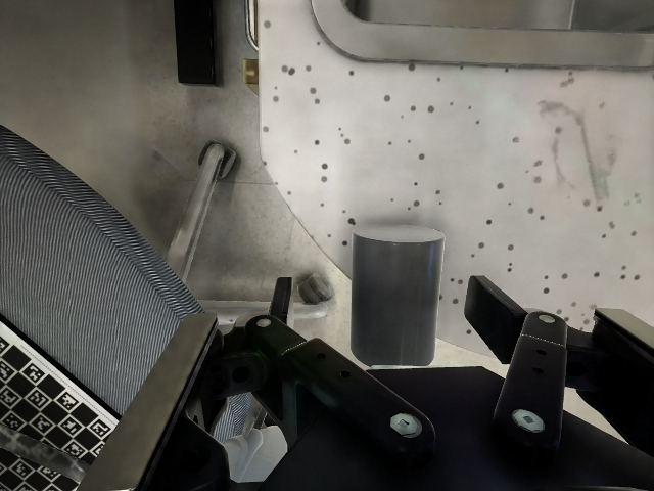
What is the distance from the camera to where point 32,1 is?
0.653 metres

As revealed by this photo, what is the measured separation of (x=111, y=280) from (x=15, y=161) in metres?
0.130

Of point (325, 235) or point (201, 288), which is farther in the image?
point (201, 288)

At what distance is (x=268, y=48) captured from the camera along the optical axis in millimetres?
165

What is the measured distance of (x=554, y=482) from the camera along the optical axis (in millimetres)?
64

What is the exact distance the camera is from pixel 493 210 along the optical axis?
0.186m

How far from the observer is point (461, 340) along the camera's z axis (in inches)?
8.05

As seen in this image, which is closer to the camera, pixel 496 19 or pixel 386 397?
pixel 386 397

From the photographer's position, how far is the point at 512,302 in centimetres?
13.2

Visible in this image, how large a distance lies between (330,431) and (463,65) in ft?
0.558

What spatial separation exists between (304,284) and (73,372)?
467 millimetres

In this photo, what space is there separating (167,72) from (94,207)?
0.476 meters

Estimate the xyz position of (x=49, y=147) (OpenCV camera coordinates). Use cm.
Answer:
(-57.2, -20.1, 71.8)

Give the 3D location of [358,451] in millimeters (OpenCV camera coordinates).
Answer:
(6, 42, 70)

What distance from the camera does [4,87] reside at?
2.261 feet

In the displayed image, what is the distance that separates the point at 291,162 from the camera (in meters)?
0.178

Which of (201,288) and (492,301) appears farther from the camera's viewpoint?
(201,288)
